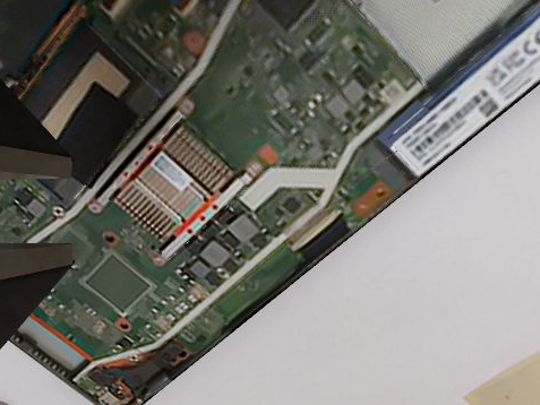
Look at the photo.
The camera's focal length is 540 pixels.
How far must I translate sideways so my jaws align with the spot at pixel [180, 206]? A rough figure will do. 3 cm right.
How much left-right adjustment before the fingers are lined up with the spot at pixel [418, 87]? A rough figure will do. 12 cm right.
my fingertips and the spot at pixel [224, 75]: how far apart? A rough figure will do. About 8 cm.
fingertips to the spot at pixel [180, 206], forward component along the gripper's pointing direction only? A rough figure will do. About 6 cm.
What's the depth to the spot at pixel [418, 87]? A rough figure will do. About 19 cm.
